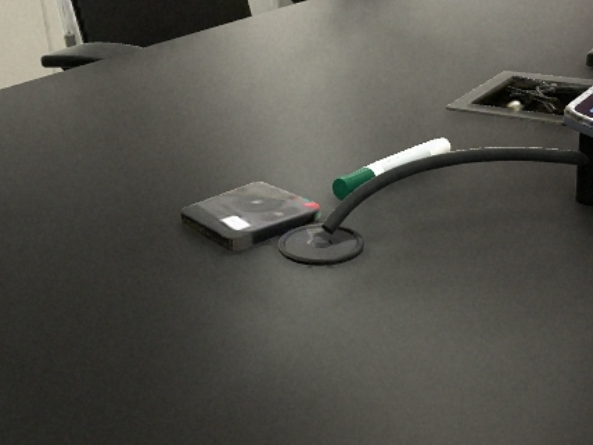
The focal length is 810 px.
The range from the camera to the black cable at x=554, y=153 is 62 centimeters.
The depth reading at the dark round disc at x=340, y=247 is 57 centimeters.
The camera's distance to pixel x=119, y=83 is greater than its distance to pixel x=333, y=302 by 51 centimeters.
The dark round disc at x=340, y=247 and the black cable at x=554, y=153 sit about 18 centimeters from each other.
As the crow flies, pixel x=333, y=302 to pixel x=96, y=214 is 24 centimeters.
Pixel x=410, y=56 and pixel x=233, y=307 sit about 66 centimeters from each other.
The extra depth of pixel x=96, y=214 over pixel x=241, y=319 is 15 centimeters.
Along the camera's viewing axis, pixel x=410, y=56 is 108 centimeters out.
